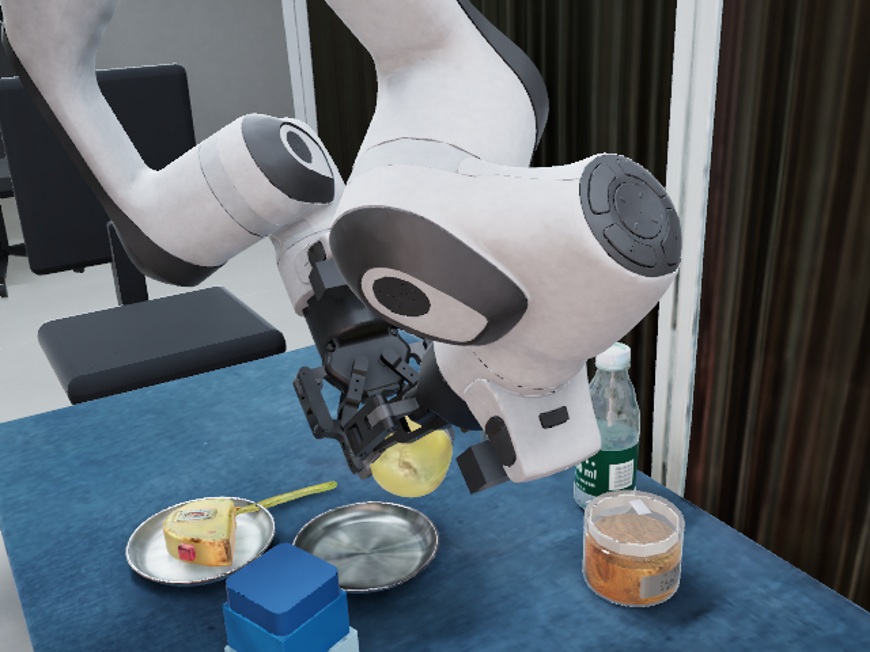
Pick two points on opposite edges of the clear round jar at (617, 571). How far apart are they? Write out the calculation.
Actual size ≈ 8.1 cm
Opposite edges: (583, 568), (679, 577)
Apparent size = √((679 - 583)² + (577 - 568)²) = 96 px
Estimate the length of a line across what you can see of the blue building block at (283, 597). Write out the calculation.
Actual size ≈ 8.2 cm
Opposite edges: (228, 597), (346, 597)
Apparent size = 346 - 228 = 118 px
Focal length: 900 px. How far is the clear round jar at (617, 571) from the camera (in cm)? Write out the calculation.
Depth = focal length · actual size / apparent size = 900 · 8.1 / 96 = 75.9 cm
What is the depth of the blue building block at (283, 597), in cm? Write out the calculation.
Depth = focal length · actual size / apparent size = 900 · 8.2 / 118 = 62.5 cm
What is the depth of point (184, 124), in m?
2.019
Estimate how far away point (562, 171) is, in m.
0.451
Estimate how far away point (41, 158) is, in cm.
188.6
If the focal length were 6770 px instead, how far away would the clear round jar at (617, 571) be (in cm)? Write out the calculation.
Depth = focal length · actual size / apparent size = 6770 · 8.1 / 96 = 571.2 cm
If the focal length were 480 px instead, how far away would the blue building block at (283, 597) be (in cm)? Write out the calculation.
Depth = focal length · actual size / apparent size = 480 · 8.2 / 118 = 33.4 cm
